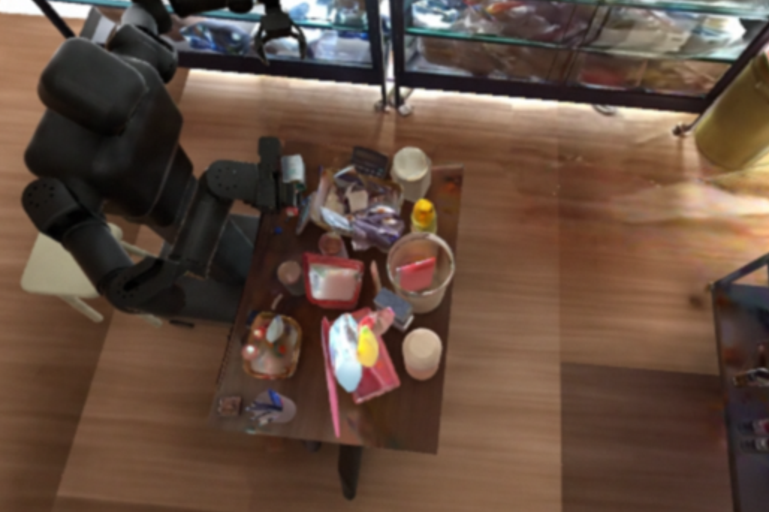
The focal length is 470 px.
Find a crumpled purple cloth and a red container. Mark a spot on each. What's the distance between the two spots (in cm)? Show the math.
Crumpled purple cloth: pixel (376, 220), depth ~ 133.1 cm
Red container: pixel (344, 276), depth ~ 128.3 cm
Difference across the image ~ 17.6 cm
Depth difference = 133.1 - 128.3 = 4.8 cm
Total distance = sqrt(difference across the image**2 + depth difference**2) = sqrt(17.6**2 + 4.8**2) = 18.2 cm
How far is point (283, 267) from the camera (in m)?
1.277
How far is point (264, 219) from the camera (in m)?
1.452
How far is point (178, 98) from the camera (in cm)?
250.5
